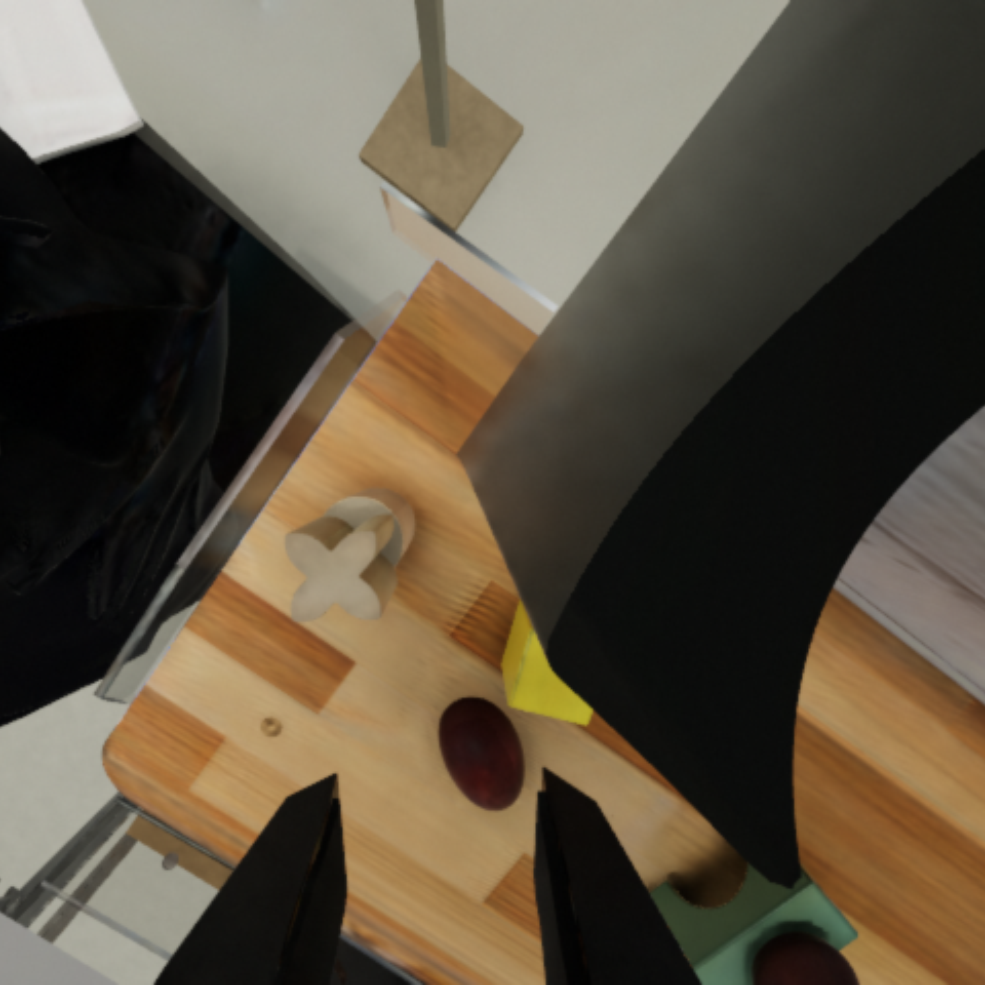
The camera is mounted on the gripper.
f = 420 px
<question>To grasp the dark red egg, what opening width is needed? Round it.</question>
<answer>0.03 meters</answer>
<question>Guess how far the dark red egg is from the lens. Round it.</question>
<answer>0.16 meters</answer>
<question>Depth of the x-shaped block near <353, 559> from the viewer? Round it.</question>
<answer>0.11 meters</answer>
